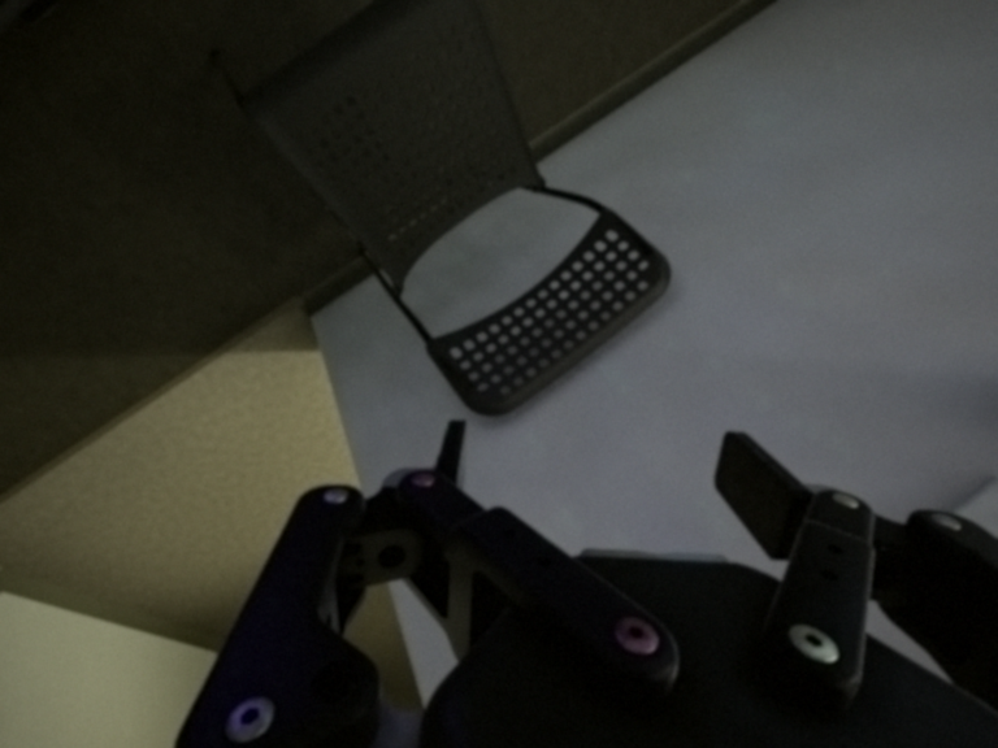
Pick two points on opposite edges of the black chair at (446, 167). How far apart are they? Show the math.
Real span ≈ 57.1 cm
Edges: (339, 24), (588, 356)
Span in the image = √((588 − 339)² + (356 − 24)²) = 415 px
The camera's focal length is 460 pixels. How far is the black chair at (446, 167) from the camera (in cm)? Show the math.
Distance from the camera = focal length × real span ÷ span in the image = 460 × 57.1 ÷ 415 = 63.3 cm
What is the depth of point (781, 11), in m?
1.214
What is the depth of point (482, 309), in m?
0.890
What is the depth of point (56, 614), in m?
1.244
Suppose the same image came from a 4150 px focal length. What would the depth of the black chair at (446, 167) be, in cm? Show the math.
Distance from the camera = focal length × real span ÷ span in the image = 4150 × 57.1 ÷ 415 = 571.0 cm
